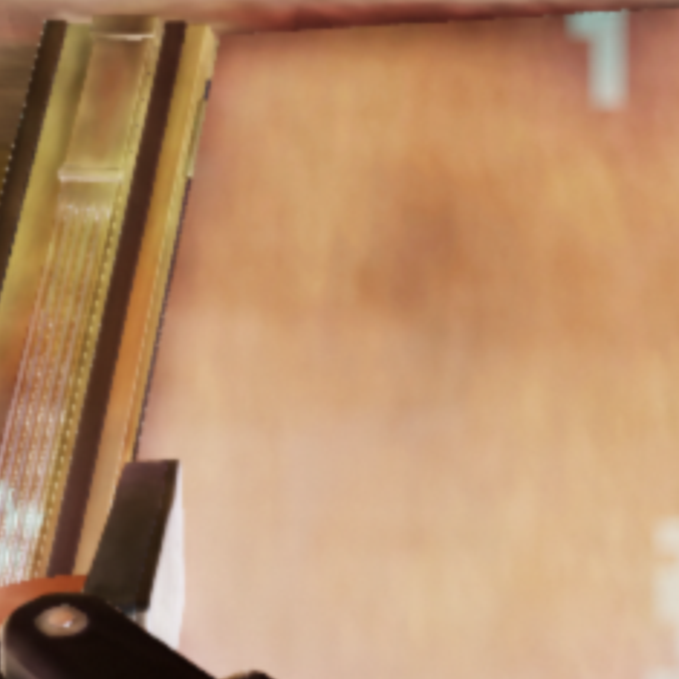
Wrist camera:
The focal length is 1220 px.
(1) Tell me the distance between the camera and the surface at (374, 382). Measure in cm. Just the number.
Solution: 29.7
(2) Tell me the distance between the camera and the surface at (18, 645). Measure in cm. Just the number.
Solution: 10.9
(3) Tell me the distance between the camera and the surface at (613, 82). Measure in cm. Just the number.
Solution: 30.3
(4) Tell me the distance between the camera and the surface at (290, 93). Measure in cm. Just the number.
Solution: 33.2
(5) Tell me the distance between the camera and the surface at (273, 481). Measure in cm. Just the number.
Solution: 29.6
